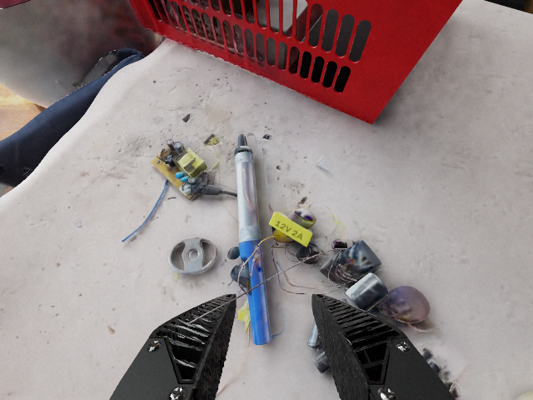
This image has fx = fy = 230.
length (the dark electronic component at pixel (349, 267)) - 4 centimetres
